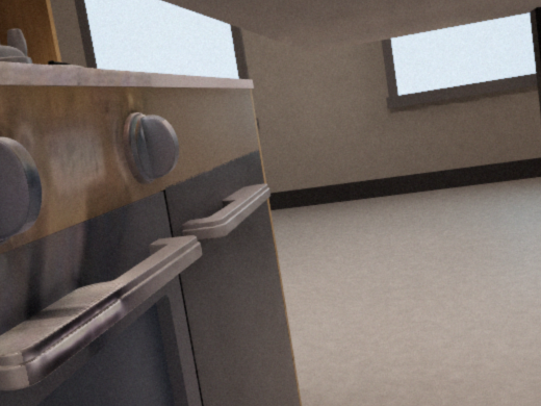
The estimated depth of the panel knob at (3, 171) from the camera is 29.2 centimeters.
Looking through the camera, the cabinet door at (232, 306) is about 67.7 centimeters away.
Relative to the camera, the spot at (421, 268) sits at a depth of 205.2 centimeters.
